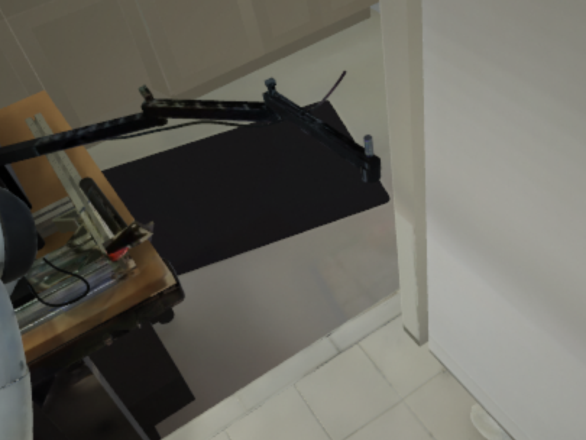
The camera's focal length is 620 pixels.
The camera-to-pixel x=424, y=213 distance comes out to 0.271 meters.
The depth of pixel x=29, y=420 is 0.601 meters.
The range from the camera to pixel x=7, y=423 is 0.565 meters.
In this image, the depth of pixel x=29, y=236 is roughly 0.662 meters.
